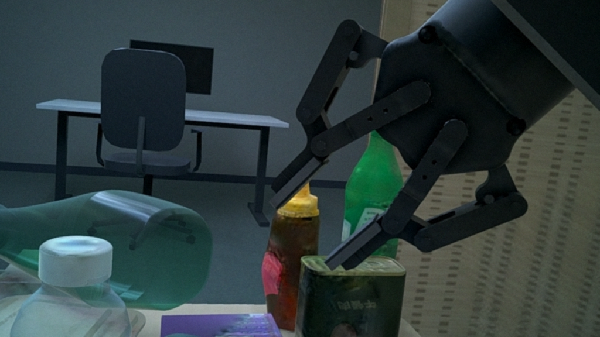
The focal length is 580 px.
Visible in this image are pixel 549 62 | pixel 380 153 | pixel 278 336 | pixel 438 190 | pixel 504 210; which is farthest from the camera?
pixel 438 190

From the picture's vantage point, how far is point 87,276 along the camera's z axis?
10.78 inches

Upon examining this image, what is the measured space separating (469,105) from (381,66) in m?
0.049

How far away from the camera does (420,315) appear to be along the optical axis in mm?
815

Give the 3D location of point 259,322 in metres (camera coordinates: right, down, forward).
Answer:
(-0.038, 0.144, 0.545)

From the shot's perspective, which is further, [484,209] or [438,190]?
[438,190]

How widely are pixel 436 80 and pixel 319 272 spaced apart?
26.7 cm

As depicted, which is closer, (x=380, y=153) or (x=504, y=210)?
(x=504, y=210)

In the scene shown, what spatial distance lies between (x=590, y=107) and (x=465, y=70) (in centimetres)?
60.4

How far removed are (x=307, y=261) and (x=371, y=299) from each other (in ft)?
0.224

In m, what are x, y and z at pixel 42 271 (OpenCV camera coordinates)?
(-0.121, 0.049, 0.274)

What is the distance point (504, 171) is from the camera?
29.6 centimetres

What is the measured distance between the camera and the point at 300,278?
21.58 inches

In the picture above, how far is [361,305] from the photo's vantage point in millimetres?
531

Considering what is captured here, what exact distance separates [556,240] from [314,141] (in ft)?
2.082

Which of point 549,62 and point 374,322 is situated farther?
point 374,322

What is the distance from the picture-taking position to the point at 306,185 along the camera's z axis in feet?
1.946

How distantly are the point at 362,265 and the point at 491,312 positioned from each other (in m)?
0.367

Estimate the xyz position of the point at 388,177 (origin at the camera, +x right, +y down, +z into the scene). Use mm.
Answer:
(91, 9, 598)

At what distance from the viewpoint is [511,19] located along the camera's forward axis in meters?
0.237

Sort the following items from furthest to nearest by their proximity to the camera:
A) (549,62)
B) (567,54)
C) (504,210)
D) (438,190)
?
(438,190), (504,210), (549,62), (567,54)

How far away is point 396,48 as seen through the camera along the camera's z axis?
0.295 metres

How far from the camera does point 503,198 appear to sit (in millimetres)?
290
